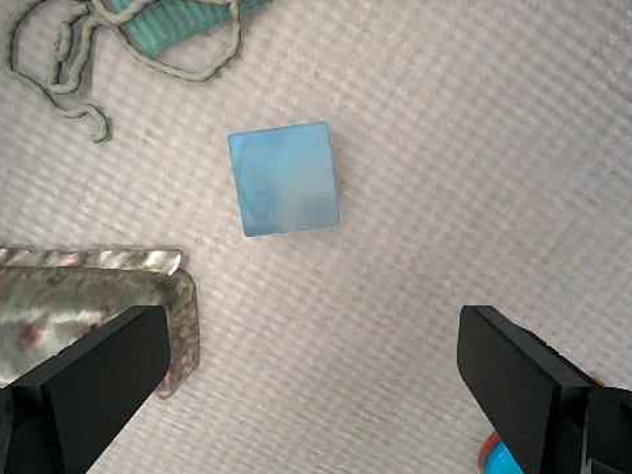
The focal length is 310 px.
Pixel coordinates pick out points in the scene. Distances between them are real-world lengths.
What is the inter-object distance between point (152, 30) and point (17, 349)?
204 millimetres

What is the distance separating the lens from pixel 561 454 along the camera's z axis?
0.051m

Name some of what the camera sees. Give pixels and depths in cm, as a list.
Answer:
- blue block (291, 199): 15.6 cm
- beige twisted cord (105, 21): 18.6 cm

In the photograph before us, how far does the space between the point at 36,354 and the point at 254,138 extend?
0.187 m

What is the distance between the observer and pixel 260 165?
153mm

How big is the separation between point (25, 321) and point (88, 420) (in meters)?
0.186

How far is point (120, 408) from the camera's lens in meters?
0.073

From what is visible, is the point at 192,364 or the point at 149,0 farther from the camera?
the point at 192,364

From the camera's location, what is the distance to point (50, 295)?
0.202 metres

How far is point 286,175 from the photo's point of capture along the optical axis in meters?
0.154

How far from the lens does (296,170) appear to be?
153mm

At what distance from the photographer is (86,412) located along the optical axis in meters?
0.063

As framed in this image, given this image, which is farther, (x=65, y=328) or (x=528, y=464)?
(x=65, y=328)

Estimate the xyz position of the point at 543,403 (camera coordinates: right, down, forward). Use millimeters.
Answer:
(40, 29, 53)

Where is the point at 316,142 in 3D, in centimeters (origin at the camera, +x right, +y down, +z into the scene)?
(0.1, -4.6, 15.0)

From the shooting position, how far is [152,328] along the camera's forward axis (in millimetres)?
85

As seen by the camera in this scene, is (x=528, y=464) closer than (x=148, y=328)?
Yes

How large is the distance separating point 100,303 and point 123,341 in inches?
5.98
